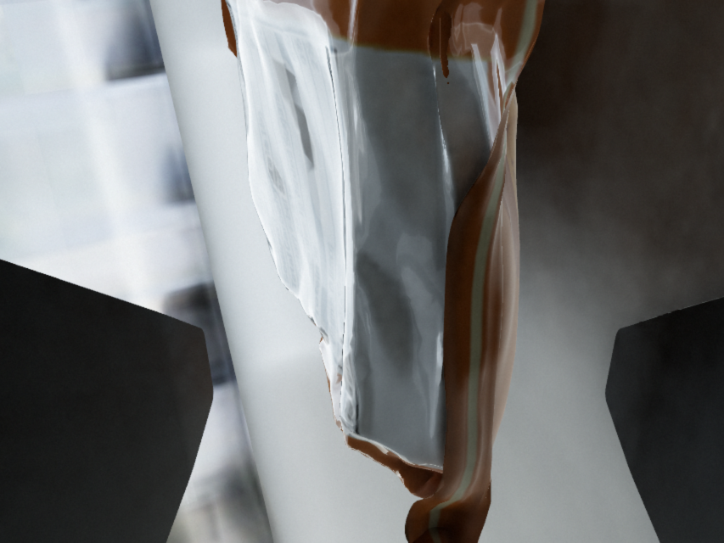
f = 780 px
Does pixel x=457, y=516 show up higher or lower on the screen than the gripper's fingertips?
Lower
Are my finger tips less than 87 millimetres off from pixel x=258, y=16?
Yes
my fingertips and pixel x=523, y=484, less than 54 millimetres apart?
No
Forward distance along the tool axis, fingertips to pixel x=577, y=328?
~23 millimetres
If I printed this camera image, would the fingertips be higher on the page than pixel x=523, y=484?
Yes
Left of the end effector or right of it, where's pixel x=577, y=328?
Right
